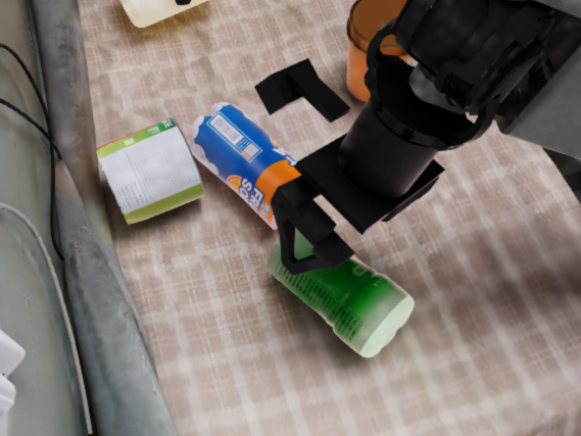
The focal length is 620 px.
<question>Need depth of the spot at pixel (25, 380) from the camera.</question>
<answer>380mm.</answer>
<question>Estimate the camera's range to the spot at pixel (157, 308).</question>
<answer>565mm.</answer>
<question>I want to know how far the spot at pixel (98, 165) is from the spot at pixel (302, 364).</question>
<answer>289mm.</answer>
<question>Which is further into the scene, the spot at pixel (127, 321) or the spot at pixel (458, 197)?</question>
<answer>The spot at pixel (458, 197).</answer>
<question>Along the viewing direction, how far away is the spot at pixel (302, 364)?</question>
<answer>553mm.</answer>
<question>distance from camera to the spot at pixel (561, 229)?</question>
<answer>620mm.</answer>
